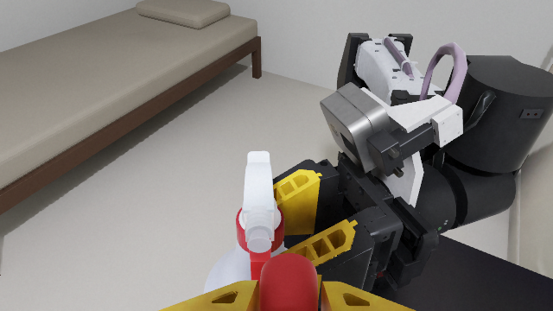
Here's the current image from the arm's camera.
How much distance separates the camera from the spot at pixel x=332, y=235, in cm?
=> approximately 20.9 centimetres
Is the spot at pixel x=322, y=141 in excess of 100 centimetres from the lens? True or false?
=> true
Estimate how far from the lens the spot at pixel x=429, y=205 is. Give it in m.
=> approximately 0.234 metres
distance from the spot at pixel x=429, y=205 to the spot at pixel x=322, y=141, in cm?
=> approximately 170.4 centimetres
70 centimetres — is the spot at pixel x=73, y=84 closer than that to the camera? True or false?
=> false
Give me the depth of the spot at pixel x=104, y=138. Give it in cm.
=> approximately 147.2 centimetres
